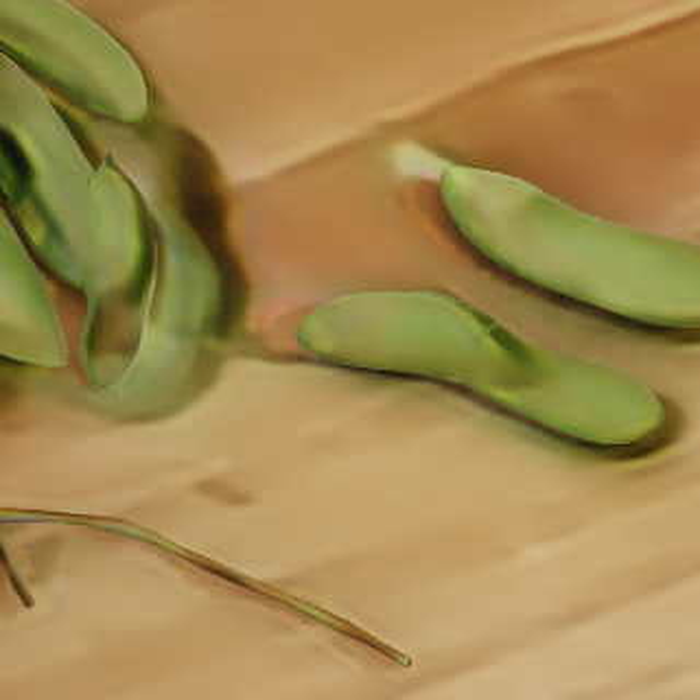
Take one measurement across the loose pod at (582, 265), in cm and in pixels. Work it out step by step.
Physical size ≈ 1.2 cm
Endpoints: (571, 297), (600, 219)
Size in the image = √((600 − 571)² + (297 − 219)²) = 83 px
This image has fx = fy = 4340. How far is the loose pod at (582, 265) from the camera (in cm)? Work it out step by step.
Distance = focal length × physical size ÷ size in the image = 4340 × 1.2 ÷ 83 = 62.7 cm
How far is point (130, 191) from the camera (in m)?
0.592
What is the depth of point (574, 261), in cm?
58.3
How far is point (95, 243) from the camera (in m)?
0.587
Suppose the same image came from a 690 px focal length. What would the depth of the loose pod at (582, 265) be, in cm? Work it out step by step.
Distance = focal length × physical size ÷ size in the image = 690 × 1.2 ÷ 83 = 10.0 cm
